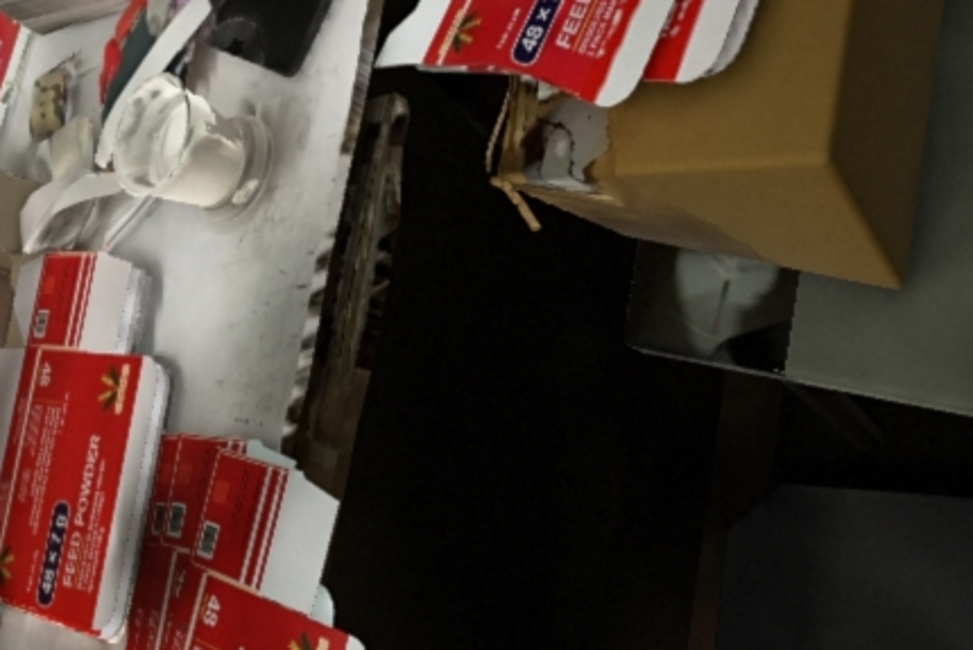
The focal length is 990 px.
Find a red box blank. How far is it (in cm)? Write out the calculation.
Location: (50, 447)
Endpoints: (29, 609), (97, 251)
Size in the image = sqrt((97 - 29)^2 + (609 - 251)^2) = 364 px
True size ≈ 31.2 cm
Distance from the camera = focal length * true size / size in the image = 990 * 31.2 / 364 = 84.9 cm
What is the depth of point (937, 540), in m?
1.026
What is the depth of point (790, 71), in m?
0.567
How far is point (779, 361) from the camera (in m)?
0.750
